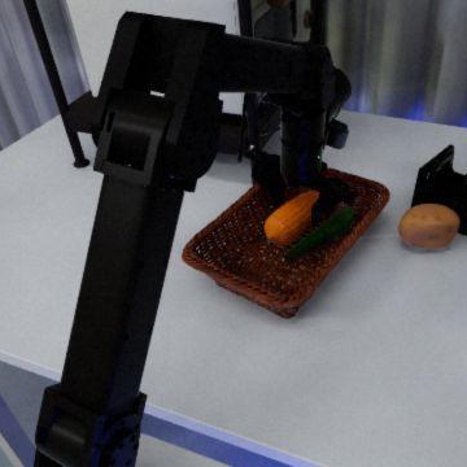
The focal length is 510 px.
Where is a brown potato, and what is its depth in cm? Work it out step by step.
Position in the image: (436, 230)
Opposite edges: (398, 226), (459, 226)
Span in the image = 459 - 398 = 61 px
True span ≈ 8.8 cm
Distance from the camera = focal length * true span / span in the image = 510 * 8.8 / 61 = 73.6 cm
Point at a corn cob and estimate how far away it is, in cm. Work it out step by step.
Position in the image: (283, 226)
Opposite edges: (282, 205), (305, 228)
Span in the image = sqrt((305 - 282)^2 + (228 - 205)^2) = 33 px
True span ≈ 4.9 cm
Distance from the camera = focal length * true span / span in the image = 510 * 4.9 / 33 = 75.7 cm
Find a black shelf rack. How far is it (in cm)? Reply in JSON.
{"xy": [74, 112], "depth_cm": 90.0}
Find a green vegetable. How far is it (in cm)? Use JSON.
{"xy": [317, 238], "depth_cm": 74.0}
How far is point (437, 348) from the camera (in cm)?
62.9
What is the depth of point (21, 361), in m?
0.64
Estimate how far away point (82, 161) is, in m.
0.97
